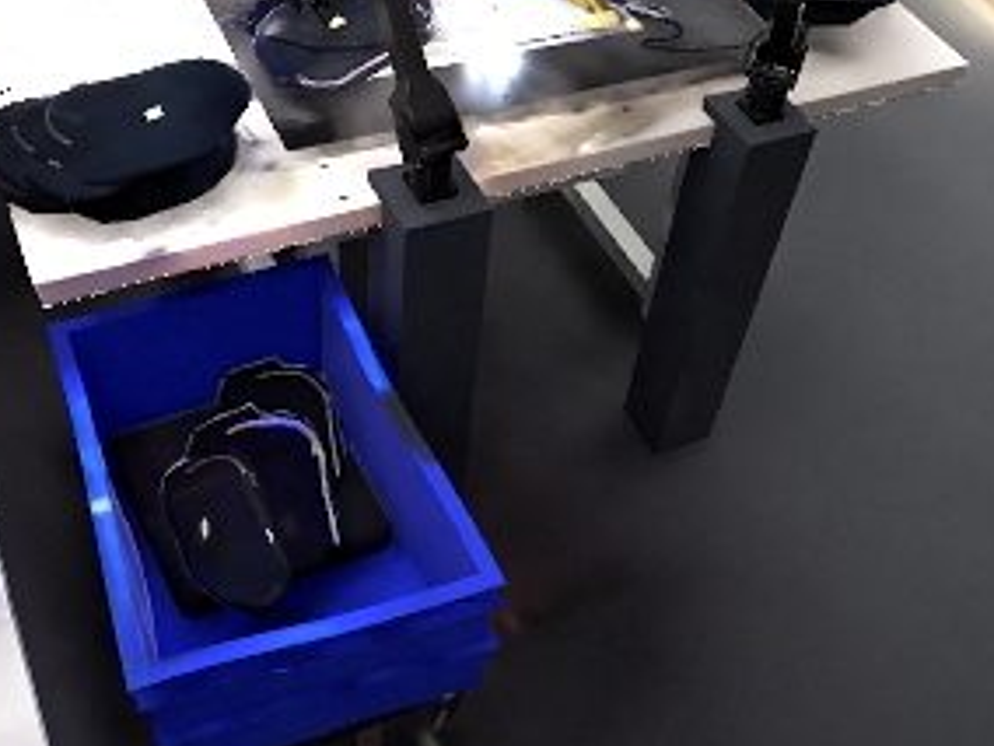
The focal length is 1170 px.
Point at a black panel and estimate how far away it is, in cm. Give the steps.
Position in the image: (236, 541)
Opposite edges: (179, 553), (272, 519)
Apparent size = sqrt((272 - 179)^2 + (553 - 519)^2) = 99 px
Actual size ≈ 14.1 cm
Depth = focal length * actual size / apparent size = 1170 * 14.1 / 99 = 166.6 cm
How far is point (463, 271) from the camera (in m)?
1.788
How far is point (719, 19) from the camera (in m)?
2.139
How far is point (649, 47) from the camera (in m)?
2.042
